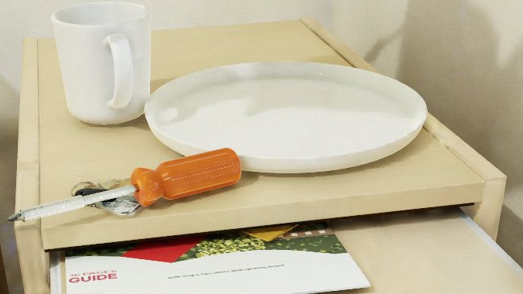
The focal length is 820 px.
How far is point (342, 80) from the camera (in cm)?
86.4
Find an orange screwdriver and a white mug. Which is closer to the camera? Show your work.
Orange screwdriver: pixel (220, 168), depth ~ 64.4 cm
White mug: pixel (85, 48), depth ~ 73.6 cm
Compare the depths: 64.4 < 73.6
Answer: orange screwdriver
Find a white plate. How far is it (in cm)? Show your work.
Location: (346, 117)
Opposite edges: (145, 117), (426, 117)
Apparent size = 426 - 145 = 281 px
True size ~ 26.2 cm
Distance from the camera = focal length * true size / apparent size = 820 * 26.2 / 281 = 76.5 cm
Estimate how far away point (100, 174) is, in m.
0.691
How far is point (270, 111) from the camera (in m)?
0.795
